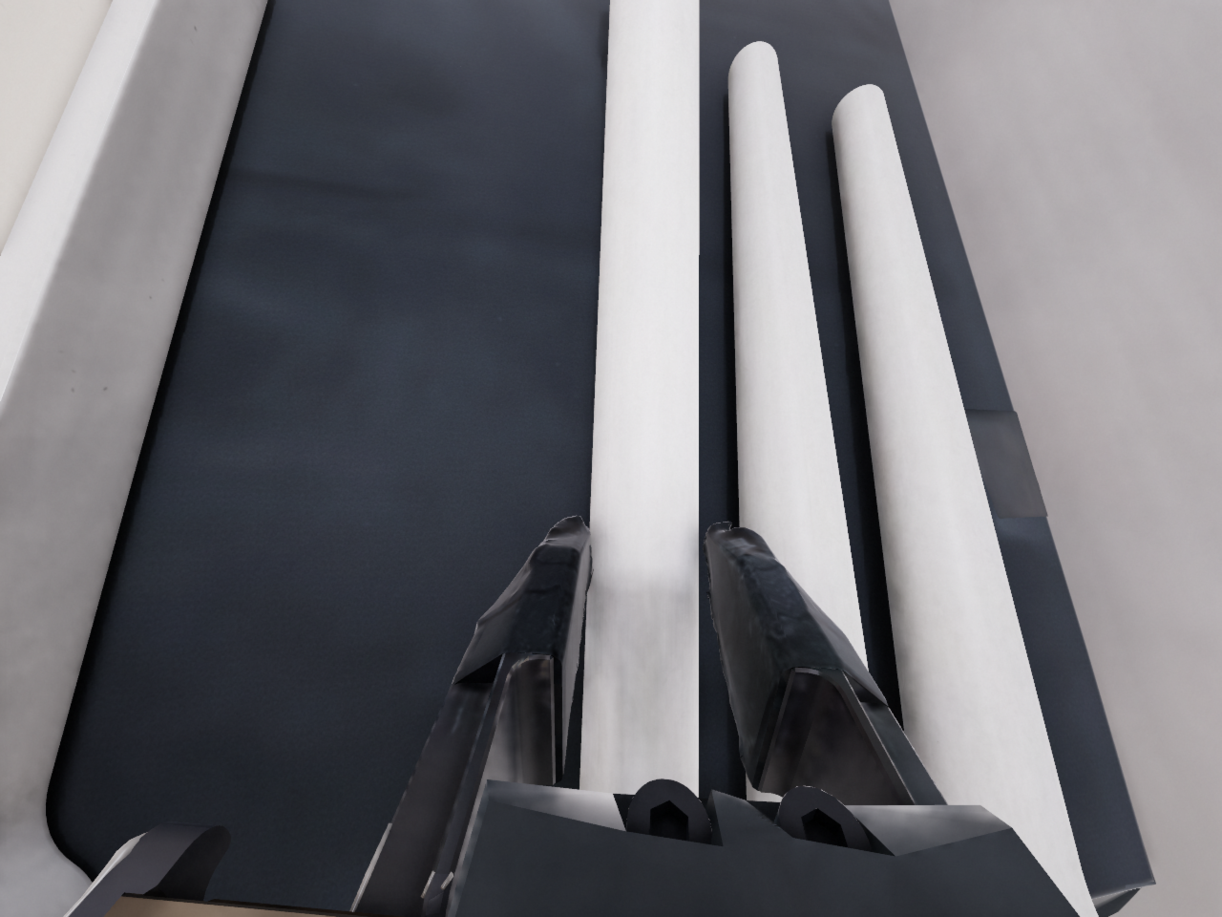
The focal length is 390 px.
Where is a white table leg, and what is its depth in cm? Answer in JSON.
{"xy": [663, 571], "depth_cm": 9.6}
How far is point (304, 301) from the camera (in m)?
0.16
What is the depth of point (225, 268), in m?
0.15
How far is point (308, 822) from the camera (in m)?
0.12
